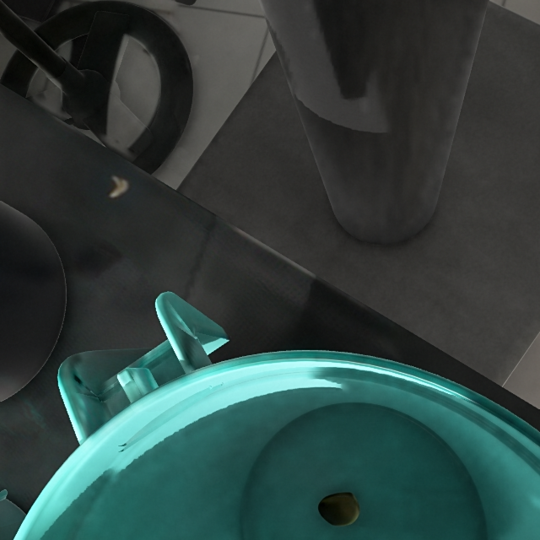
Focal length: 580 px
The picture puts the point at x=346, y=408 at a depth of 29.3 cm.
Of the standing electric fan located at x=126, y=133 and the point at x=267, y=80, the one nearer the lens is the point at x=267, y=80.
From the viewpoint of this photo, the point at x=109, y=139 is 107.2 cm away.
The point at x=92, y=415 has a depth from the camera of 14.9 cm.
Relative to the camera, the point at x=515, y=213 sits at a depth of 68.4 cm.
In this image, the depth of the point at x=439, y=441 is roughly 28.1 cm.
